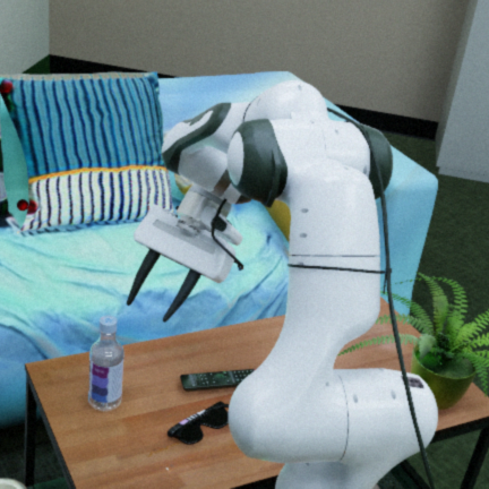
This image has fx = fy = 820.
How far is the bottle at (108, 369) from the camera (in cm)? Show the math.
Real size ≈ 6.4 cm
Edge pixels: (89, 369), (123, 370)
Apparent size = sqrt((123 - 89)^2 + (370 - 369)^2) = 34 px
Distance from the camera = focal length * real size / apparent size = 820 * 6.4 / 34 = 154.4 cm
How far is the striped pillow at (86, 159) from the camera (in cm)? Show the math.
Real size ≈ 42.6 cm
Edge pixels: (76, 73), (94, 221)
Apparent size = sqrt((94 - 76)^2 + (221 - 73)^2) = 149 px
Distance from the camera = focal length * real size / apparent size = 820 * 42.6 / 149 = 234.4 cm
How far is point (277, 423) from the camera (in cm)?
93.3
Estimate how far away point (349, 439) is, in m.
0.948
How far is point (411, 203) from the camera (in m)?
2.260
